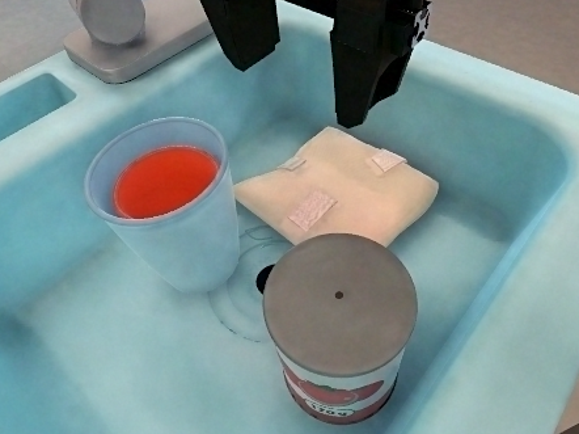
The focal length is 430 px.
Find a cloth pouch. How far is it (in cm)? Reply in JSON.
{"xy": [337, 169], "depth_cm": 21.6}
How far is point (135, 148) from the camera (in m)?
0.168
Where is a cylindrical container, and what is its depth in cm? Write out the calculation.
Pixel: (334, 300)
Edges: (276, 350), (417, 301)
Span in the image = sqrt((417 - 276)^2 + (350 - 301)^2) = 149 px
Actual span: about 4.3 cm
Distance from the camera = focal length * actual span / span in the image = 430 * 4.3 / 149 = 12.4 cm
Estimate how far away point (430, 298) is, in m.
0.186
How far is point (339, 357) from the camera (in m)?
0.115
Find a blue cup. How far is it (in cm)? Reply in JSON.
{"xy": [194, 257], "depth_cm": 16.2}
